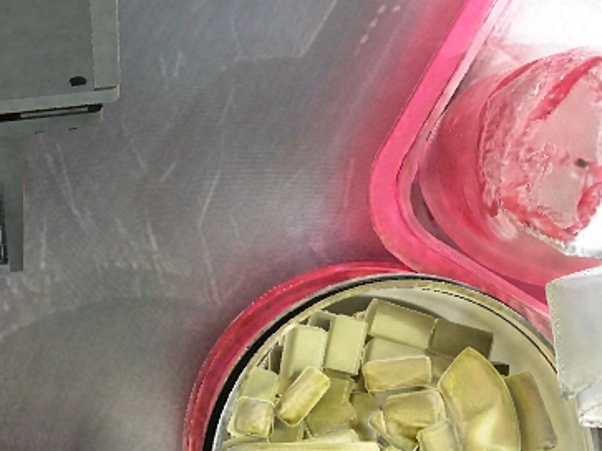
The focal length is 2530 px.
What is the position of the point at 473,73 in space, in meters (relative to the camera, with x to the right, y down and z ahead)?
(0.060, -0.053, 0.878)

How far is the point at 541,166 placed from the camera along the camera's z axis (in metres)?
0.783

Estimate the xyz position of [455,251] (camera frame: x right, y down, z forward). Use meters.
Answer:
(0.054, 0.009, 0.894)

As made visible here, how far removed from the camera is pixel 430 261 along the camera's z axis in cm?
84.8

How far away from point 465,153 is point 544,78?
3.8cm

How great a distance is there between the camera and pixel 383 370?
2.705 feet

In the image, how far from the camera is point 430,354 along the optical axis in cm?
83.8

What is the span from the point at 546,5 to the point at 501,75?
0.228 feet

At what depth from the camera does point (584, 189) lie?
30.79 inches

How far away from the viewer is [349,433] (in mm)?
829

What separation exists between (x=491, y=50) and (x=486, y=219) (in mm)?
93

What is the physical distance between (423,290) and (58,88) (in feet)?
0.802

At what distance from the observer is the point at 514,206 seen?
77.9 cm

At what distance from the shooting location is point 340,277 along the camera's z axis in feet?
2.941

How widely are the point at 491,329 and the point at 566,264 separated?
1.61 inches

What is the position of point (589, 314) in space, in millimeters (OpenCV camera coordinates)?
(87, 27, 761)

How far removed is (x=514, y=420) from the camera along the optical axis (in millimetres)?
819

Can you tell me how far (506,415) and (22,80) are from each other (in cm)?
27.8
